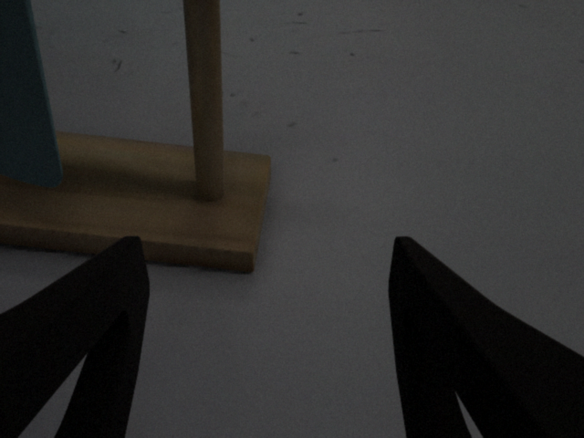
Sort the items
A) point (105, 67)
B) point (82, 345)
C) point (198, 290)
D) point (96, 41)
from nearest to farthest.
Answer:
point (82, 345) → point (198, 290) → point (105, 67) → point (96, 41)

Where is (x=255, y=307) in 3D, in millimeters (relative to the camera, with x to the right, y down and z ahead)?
(-18, 44, 278)

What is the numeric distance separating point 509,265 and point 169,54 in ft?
0.99

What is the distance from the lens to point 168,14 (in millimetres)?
496

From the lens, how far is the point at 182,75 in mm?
426

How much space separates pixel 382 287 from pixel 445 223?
0.222ft

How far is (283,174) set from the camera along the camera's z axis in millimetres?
352

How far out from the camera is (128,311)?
0.327 feet

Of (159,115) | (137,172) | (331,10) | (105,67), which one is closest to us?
(137,172)

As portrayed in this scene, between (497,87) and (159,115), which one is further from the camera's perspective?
(497,87)

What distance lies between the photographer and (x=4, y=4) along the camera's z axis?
8.47 inches

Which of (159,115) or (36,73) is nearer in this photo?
(36,73)

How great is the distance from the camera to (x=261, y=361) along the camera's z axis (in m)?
0.26

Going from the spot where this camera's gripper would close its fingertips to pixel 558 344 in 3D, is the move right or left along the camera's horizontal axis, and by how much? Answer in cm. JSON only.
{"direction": "right", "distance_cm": 3.5}

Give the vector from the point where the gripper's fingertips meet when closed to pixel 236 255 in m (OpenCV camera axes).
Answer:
(-0.023, 0.010, 0.171)

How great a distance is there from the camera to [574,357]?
62 mm

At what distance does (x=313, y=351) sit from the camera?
0.860 ft

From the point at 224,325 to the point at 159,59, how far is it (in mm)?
255

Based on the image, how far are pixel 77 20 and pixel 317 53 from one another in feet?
0.67

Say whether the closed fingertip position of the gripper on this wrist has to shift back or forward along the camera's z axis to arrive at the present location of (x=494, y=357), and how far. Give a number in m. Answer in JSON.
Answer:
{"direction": "back", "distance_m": 0.049}

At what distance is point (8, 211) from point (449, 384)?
25.9 cm

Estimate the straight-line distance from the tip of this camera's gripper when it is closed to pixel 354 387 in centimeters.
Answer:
15.8

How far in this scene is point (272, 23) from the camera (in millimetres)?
500

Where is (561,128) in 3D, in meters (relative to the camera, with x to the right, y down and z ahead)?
(0.200, -0.067, 0.416)

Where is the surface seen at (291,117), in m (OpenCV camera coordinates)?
(0.000, -0.072, 0.398)

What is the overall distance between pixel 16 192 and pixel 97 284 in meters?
0.24

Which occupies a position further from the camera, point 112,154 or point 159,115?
point 159,115
